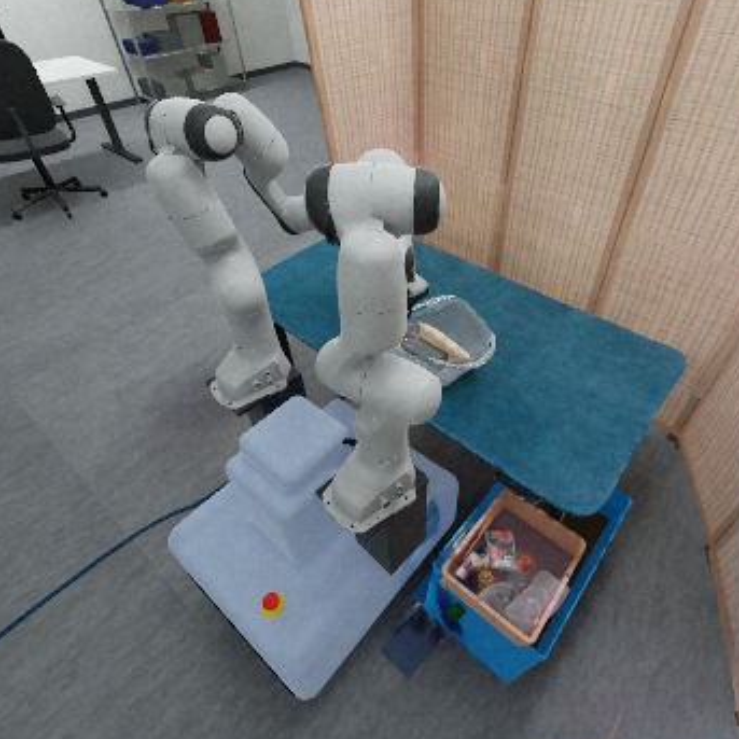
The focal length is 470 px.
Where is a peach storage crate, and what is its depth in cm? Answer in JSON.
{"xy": [528, 621], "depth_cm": 112.8}
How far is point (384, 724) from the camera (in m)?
1.326
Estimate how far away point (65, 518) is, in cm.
177.0
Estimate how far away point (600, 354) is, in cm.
143.1
